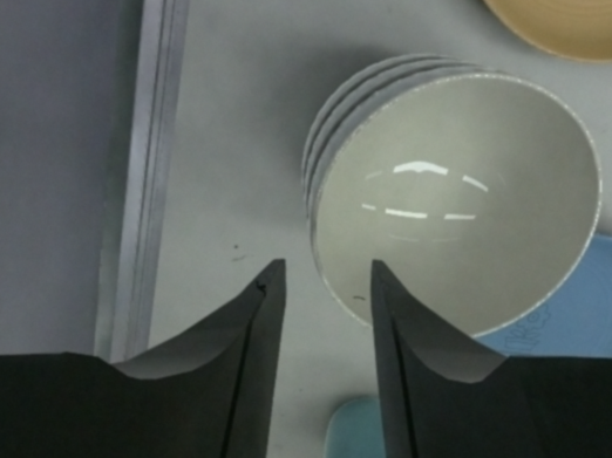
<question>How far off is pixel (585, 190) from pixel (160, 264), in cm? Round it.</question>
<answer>25 centimeters</answer>
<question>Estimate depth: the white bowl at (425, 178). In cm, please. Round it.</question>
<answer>22 centimeters</answer>
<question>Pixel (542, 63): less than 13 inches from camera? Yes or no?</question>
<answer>yes</answer>
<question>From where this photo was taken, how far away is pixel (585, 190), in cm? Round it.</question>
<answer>17 centimeters</answer>
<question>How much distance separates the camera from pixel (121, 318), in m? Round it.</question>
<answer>0.34 meters</answer>
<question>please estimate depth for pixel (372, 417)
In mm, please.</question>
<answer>343 millimeters</answer>
